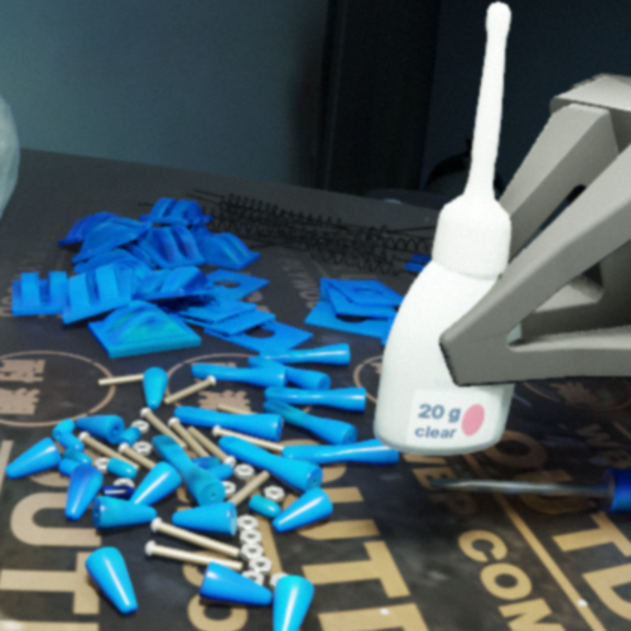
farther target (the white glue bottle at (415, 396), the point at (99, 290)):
the point at (99, 290)
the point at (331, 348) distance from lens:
30.2 centimeters
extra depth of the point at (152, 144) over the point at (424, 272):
107.9 centimeters
